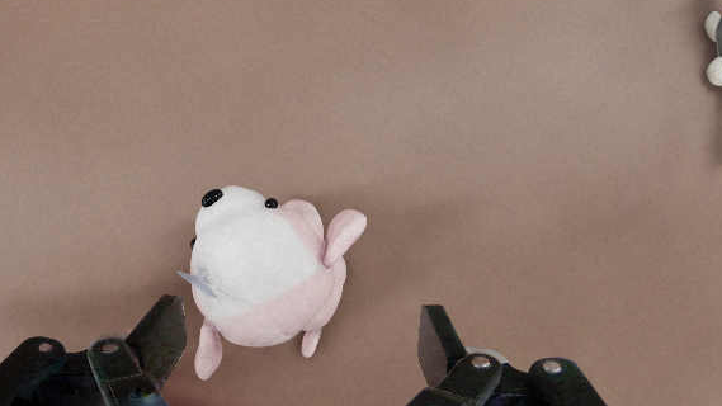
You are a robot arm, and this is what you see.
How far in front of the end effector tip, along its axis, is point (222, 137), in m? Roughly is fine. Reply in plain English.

In the gripper's forward direction, the gap from the tips to point (222, 137) measures 0.28 metres.

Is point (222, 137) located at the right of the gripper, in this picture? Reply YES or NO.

NO

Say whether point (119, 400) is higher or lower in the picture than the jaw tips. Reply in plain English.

In the picture, point (119, 400) appears lower than the jaw tips.

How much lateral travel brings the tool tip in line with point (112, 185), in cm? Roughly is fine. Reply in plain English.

The sideways correction needed to align the end effector with point (112, 185) is 23 centimetres left.

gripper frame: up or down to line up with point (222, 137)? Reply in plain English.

To aim directly at point (222, 137), the end effector must shift, in its own frame, up.

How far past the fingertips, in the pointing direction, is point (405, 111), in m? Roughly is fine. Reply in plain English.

The approach-axis offset between the TCP and point (405, 111) is 0.29 metres.

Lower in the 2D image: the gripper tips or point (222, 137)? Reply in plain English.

In the 2D image, the gripper tips appear lower than point (222, 137).

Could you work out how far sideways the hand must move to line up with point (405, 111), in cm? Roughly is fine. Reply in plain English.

The sideways correction needed to align the end effector with point (405, 111) is 8 centimetres right.

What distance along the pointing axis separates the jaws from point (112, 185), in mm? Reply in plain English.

In the gripper's forward direction, the gap from the tips to point (112, 185) measures 276 millimetres.

